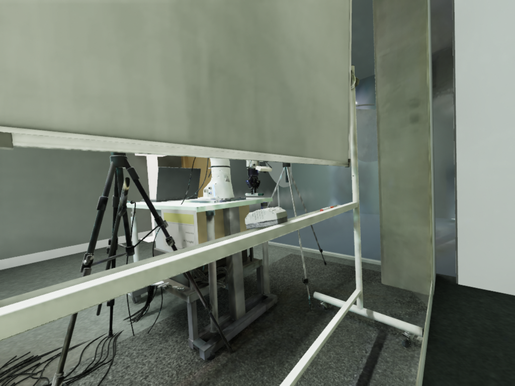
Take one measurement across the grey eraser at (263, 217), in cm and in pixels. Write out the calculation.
True size ≈ 14.6 cm
Opposite edges: (244, 221), (287, 213)
Apparent size = √((287 − 244)² + (221 − 213)²) = 44 px
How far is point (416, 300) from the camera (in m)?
1.39
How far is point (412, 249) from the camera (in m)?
1.49
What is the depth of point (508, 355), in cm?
94.6
